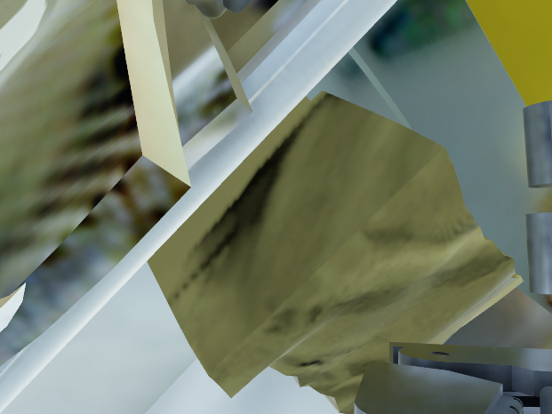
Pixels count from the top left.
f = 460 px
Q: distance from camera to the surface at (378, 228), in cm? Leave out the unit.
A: 25.4
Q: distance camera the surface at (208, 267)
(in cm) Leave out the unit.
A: 30.9
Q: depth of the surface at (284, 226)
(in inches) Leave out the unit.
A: 11.1
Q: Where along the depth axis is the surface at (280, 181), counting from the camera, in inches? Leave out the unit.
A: 11.8
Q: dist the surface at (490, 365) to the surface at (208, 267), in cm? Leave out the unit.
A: 25.6
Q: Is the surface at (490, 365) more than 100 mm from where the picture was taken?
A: No
